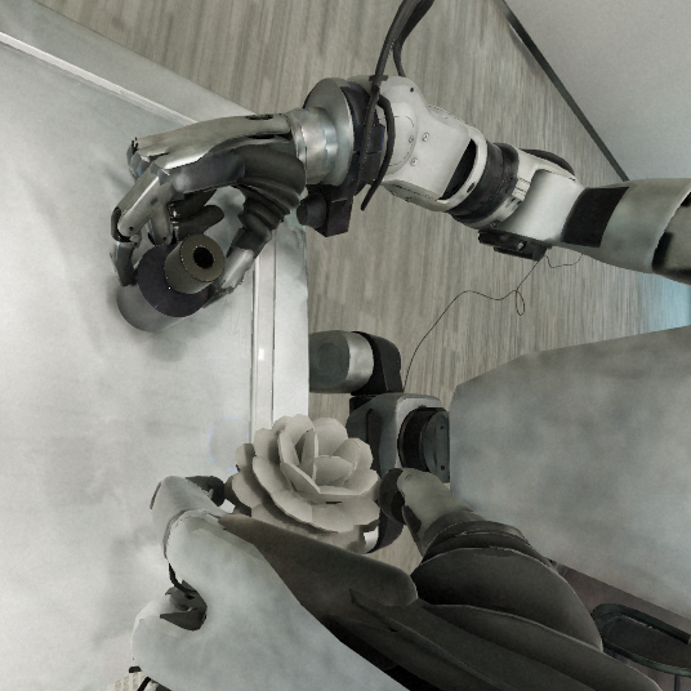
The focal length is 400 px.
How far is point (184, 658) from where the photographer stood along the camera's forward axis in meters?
0.06

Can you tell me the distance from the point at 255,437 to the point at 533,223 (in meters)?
0.34

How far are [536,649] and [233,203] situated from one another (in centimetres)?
33.3

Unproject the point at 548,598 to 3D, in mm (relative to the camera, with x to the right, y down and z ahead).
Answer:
(31, 40, 63)

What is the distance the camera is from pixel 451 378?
1999 mm

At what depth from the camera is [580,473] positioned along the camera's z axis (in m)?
0.33

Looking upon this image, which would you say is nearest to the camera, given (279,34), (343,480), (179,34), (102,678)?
(343,480)

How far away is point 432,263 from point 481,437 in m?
1.67

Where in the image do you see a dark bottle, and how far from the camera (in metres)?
(172, 272), 0.200 metres

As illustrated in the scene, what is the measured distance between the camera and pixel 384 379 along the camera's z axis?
568 mm

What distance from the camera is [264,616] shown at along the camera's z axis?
0.06 metres

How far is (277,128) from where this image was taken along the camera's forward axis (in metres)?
0.24

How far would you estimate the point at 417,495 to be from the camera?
0.384 feet

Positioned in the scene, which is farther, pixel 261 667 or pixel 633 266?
pixel 633 266

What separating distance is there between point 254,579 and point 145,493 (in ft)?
0.74

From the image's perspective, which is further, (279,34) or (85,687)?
(279,34)

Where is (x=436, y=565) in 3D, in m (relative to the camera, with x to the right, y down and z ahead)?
(0.015, 0.037, 0.065)

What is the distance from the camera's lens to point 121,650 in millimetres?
214
